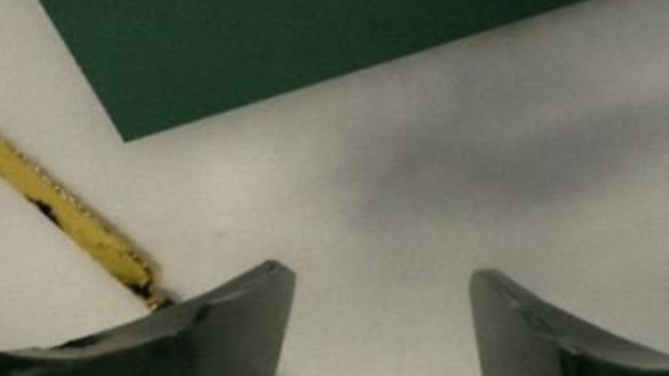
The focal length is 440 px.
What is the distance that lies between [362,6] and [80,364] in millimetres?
123

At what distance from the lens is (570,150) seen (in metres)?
0.166

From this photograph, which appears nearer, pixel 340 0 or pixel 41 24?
pixel 340 0

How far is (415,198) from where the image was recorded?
185 mm

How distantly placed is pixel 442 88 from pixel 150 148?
120mm

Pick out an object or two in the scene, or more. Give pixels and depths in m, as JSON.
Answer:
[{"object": "knife", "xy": [137, 271], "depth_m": 0.215}]

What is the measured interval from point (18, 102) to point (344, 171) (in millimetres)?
127

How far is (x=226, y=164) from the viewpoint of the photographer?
192 millimetres

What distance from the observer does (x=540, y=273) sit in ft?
0.623

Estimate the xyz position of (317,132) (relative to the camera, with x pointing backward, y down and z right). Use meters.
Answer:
(-0.180, -0.021, -0.004)

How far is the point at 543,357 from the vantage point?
78 millimetres

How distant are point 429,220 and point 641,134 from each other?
0.092 meters

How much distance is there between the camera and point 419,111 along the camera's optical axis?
17.0 centimetres

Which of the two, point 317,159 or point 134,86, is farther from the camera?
point 317,159

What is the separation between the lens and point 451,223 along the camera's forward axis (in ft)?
0.613

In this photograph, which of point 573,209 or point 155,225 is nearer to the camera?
point 573,209

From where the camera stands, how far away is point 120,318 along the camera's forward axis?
0.236 meters

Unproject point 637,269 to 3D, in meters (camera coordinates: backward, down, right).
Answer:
(-0.181, 0.038, 0.143)
